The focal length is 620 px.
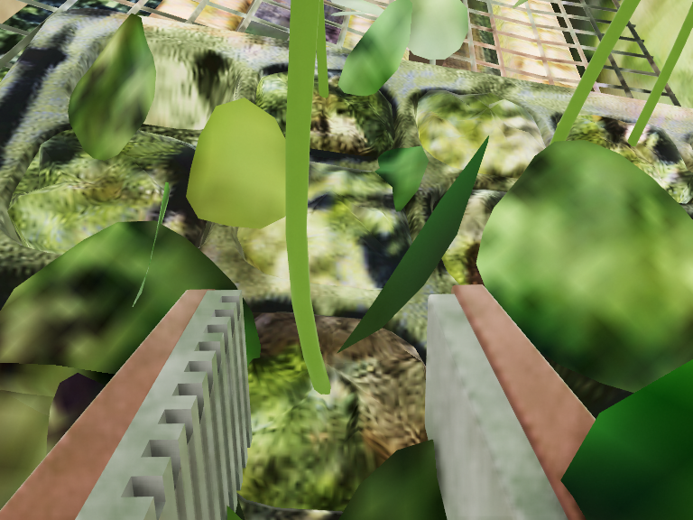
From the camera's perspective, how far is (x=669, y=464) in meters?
0.030

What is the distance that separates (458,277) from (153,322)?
2.40 inches

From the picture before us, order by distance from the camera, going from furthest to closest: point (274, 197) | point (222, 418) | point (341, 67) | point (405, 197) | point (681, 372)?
point (341, 67) → point (405, 197) → point (274, 197) → point (222, 418) → point (681, 372)

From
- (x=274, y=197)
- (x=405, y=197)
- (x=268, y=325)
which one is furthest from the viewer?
(x=405, y=197)

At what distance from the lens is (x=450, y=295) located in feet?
0.234

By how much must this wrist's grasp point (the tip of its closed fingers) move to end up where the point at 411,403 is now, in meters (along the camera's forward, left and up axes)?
(0.024, -0.012, -0.011)

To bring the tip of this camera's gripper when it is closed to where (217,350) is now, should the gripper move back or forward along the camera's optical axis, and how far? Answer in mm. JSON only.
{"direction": "back", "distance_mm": 17}

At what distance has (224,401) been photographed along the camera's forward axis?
0.060 metres

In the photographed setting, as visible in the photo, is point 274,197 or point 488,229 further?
point 488,229

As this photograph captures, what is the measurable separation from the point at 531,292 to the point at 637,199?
2.7cm

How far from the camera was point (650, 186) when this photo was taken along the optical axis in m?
0.111

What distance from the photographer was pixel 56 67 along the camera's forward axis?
148mm

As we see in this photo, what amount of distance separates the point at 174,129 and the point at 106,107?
36mm

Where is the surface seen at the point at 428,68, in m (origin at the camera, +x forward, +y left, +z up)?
(0.184, -0.024, 0.057)

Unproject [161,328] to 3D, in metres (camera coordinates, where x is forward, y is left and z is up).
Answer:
(0.062, 0.019, -0.007)

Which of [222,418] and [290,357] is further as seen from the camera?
[290,357]

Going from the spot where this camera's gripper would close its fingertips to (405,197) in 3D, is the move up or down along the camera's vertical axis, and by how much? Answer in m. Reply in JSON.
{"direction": "up", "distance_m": 0.026}

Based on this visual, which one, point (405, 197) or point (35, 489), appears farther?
point (405, 197)

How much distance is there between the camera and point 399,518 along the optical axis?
0.063 m

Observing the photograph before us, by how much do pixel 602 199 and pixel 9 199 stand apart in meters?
0.108

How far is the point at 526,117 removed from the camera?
0.172m

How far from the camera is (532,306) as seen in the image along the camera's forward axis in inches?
4.01

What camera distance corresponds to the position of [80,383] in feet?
0.229

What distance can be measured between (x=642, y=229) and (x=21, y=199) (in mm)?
109

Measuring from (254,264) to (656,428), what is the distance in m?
0.095

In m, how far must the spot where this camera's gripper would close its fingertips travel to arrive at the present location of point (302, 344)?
0.009

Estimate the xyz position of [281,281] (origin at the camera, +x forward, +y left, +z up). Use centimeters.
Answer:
(11.4, 1.2, -0.4)
